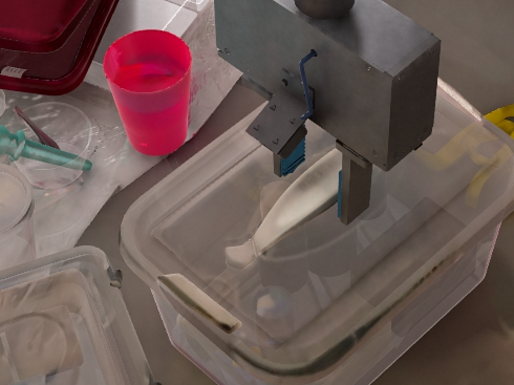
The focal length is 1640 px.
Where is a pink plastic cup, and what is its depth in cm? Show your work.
Location: (132, 63)
Opposite edges: (136, 31), (178, 148)
Span in the image = √((178 − 136)² + (148 − 31)²) = 124 px
Real span ≈ 9.8 cm
Distance = focal length × real span / span in the image = 1640 × 9.8 / 124 = 129.6 cm
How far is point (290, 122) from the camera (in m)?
0.996
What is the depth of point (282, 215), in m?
1.079
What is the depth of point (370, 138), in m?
0.974
